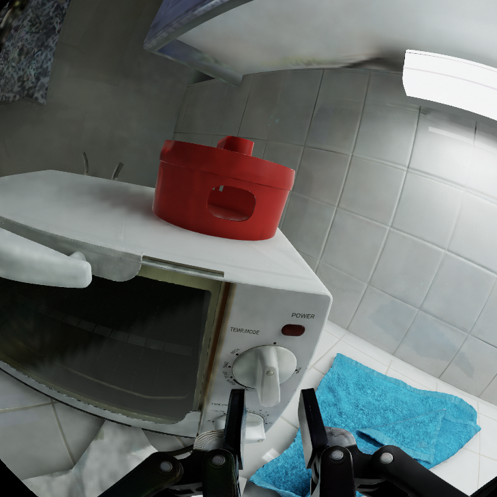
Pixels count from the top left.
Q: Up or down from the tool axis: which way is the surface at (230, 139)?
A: up
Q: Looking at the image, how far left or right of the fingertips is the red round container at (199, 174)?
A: left: 48 millimeters
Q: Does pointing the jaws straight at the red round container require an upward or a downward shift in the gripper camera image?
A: up
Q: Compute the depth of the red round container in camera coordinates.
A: 153 millimeters
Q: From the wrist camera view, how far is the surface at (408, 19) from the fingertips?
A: 439 millimeters
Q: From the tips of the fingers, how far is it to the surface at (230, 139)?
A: 176 millimeters
